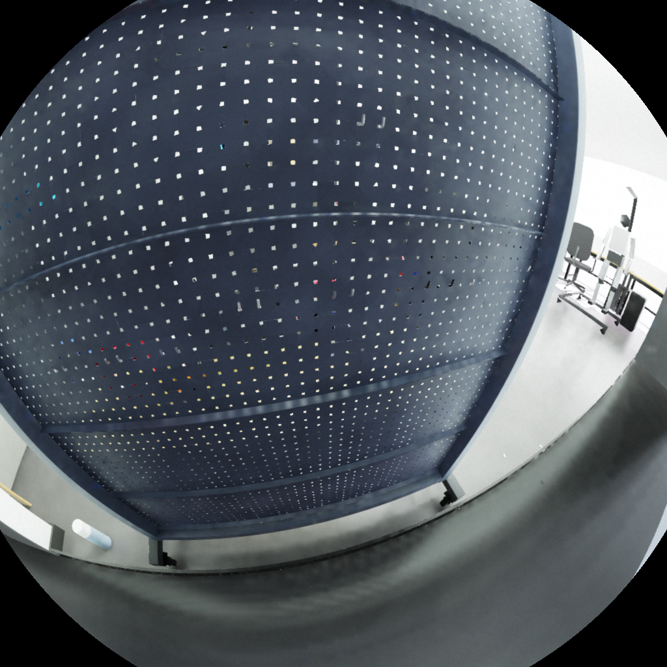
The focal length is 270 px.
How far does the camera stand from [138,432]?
1.215 ft

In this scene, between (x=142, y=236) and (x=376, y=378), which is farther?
(x=376, y=378)

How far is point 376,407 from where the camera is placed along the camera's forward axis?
0.51 m

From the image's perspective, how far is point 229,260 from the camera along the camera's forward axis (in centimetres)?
27.6

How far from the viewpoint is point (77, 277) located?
0.699 feet

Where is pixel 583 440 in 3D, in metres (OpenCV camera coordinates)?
(1.507, 0.647, 1.009)

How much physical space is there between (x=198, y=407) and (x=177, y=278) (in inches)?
8.55

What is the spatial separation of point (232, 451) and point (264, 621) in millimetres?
727

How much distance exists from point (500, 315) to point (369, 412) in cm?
33.8

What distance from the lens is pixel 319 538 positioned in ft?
2.59

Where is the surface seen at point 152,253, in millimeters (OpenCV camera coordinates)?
(-201, -89, 240)

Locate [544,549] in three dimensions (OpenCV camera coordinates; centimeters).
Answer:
(88.6, 90.8, 59.6)

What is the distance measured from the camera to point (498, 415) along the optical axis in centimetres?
126.9

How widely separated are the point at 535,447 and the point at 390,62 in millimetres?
1622

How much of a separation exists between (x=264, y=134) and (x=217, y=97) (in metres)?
0.07

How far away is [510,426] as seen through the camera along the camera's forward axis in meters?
1.19

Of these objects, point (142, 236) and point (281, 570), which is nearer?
point (142, 236)

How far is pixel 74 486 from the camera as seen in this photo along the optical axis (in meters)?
0.34

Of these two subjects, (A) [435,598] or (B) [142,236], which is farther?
(A) [435,598]

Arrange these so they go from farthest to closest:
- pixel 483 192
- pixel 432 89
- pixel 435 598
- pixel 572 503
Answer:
pixel 572 503 → pixel 435 598 → pixel 483 192 → pixel 432 89

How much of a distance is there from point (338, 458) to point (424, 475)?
0.48 metres

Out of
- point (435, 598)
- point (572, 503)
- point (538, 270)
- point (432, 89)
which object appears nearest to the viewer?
point (432, 89)

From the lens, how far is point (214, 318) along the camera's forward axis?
0.31 meters
